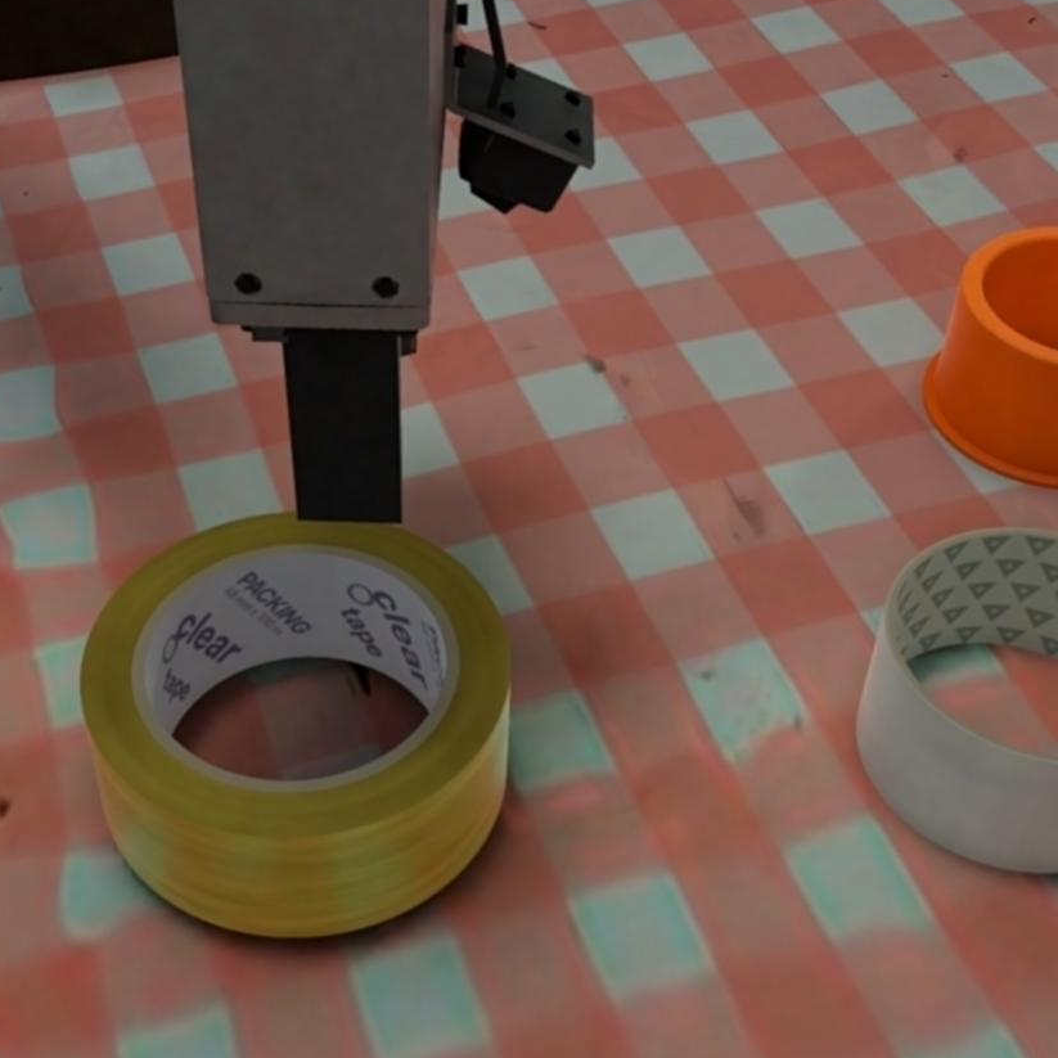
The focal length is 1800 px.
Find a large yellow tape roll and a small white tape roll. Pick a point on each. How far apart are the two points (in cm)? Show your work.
Large yellow tape roll: pixel (157, 820), depth ≈ 43.1 cm
Small white tape roll: pixel (991, 581), depth ≈ 49.5 cm
Gap across the image ≈ 22.8 cm
Depth gap = 49.5 - 43.1 = 6.4 cm
Distance = √(gap across the image² + depth gap²) = √(22.8² + 6.4²) = 23.7 cm
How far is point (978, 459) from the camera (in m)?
0.564
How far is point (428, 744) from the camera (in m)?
0.437
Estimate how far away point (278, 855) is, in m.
0.423
